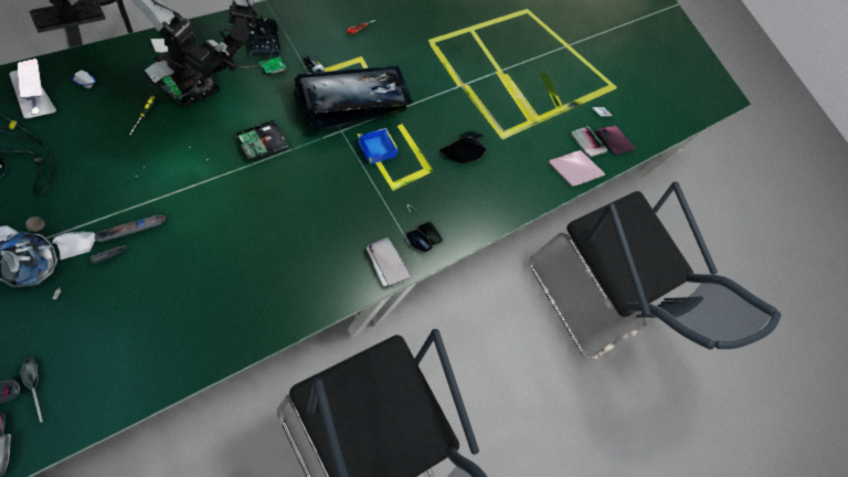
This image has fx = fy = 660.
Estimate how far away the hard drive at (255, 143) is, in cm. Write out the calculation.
Actual size ≈ 14.3 cm
Opposite edges: (241, 148), (281, 134)
Size in pixels = √((281 − 241)² + (148 − 134)²) = 42 px
Depth = focal length × actual size ÷ size in pixels = 660 × 14.3 ÷ 42 = 224.7 cm
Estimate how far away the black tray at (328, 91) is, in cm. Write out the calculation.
Actual size ≈ 39.2 cm
Opposite edges: (299, 93), (406, 84)
Size in pixels = √((406 − 299)² + (93 − 84)²) = 107 px
Depth = focal length × actual size ÷ size in pixels = 660 × 39.2 ÷ 107 = 241.8 cm
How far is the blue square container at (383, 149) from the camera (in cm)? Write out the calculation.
Actual size ≈ 11.8 cm
Opposite edges: (362, 150), (393, 141)
Size in pixels = √((393 − 362)² + (150 − 141)²) = 32 px
Depth = focal length × actual size ÷ size in pixels = 660 × 11.8 ÷ 32 = 243.4 cm
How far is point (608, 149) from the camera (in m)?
2.697
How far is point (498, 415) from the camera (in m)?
2.906
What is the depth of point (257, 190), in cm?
215.5
